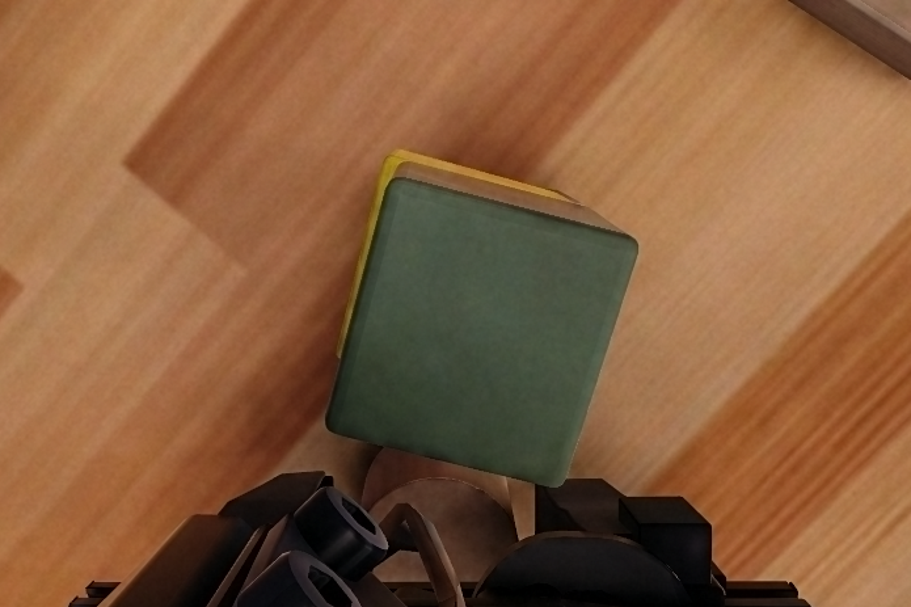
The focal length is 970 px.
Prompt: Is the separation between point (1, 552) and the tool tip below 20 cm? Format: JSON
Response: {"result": true}

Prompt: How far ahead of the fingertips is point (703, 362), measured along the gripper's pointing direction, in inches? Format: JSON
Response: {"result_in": 0.5}

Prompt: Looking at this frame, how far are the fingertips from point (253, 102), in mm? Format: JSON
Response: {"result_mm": 85}

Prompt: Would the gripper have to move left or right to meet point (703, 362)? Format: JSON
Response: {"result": "right"}

